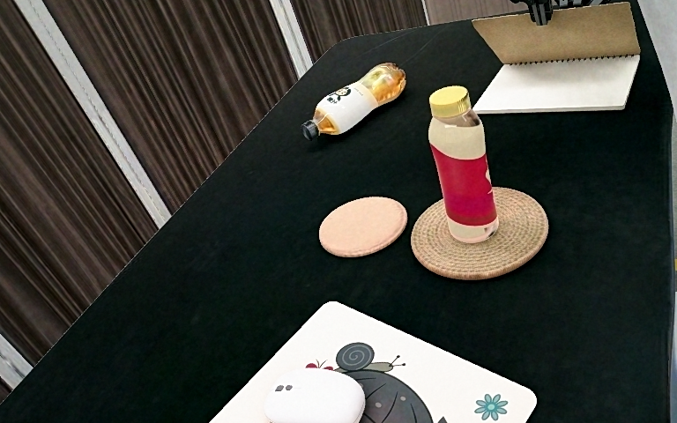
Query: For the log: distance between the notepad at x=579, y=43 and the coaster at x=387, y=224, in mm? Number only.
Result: 436
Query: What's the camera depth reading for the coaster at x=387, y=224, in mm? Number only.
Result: 730
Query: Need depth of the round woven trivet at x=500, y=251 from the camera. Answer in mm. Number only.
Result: 620
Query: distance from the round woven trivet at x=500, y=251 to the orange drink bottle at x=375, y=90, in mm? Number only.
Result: 454
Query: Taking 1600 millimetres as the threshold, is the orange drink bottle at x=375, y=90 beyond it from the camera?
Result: No.
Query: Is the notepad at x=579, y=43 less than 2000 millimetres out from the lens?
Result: Yes.
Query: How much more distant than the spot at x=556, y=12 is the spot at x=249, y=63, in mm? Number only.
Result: 722
